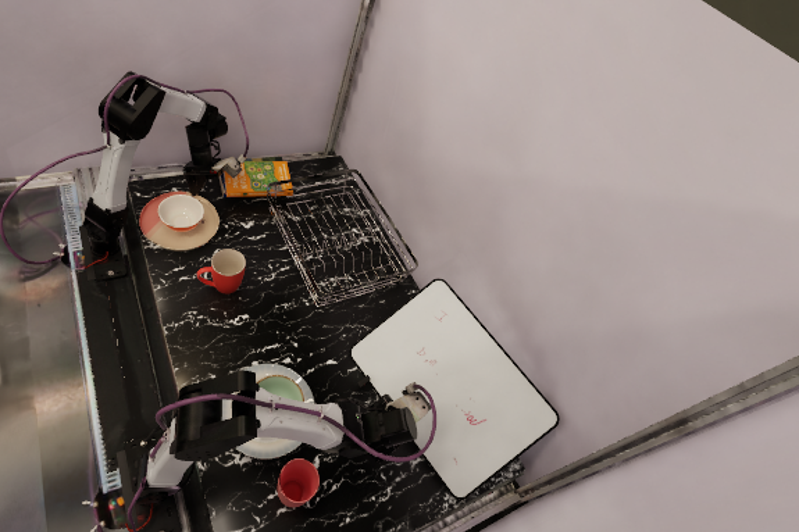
Planning a pinch grasp on the white bowl at [175, 207]: how wide is it?
A. 16.8 centimeters
B. 24.0 centimeters
C. 11.7 centimeters
C

Give me the width of the red-orange mug, please.
A. 18.3 centimeters
B. 8.9 centimeters
B

From this vantage point, how far off is the red-orange mug?
A. 242.5 centimeters
B. 124.7 centimeters
B

